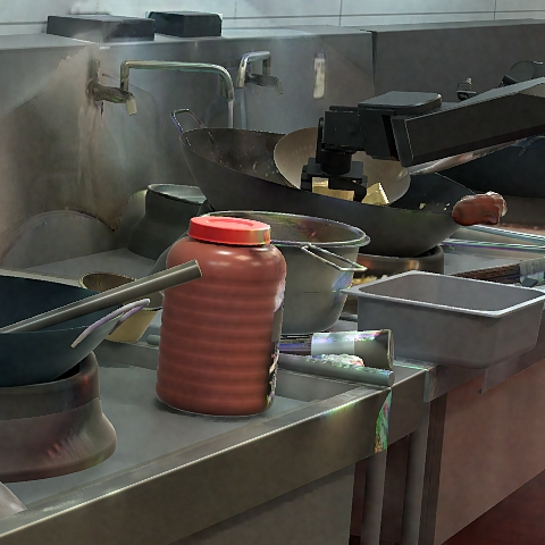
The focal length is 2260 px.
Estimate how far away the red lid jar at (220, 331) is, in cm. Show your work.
Physical span ≈ 24.9 cm
Edge pixels: (213, 415), (228, 244)
Apparent span = sqrt((228 - 213)^2 + (415 - 244)^2) = 172 px
Distance = focal length * physical span / apparent span = 2260 * 24.9 / 172 = 327.2 cm
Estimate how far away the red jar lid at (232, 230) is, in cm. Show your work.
Physical span ≈ 11.7 cm
Edge pixels: (189, 226), (269, 235)
Apparent span = sqrt((269 - 189)^2 + (235 - 226)^2) = 81 px
Distance = focal length * physical span / apparent span = 2260 * 11.7 / 81 = 326.4 cm
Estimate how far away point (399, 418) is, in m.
3.452
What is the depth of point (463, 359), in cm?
354.7
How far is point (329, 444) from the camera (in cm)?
319.9
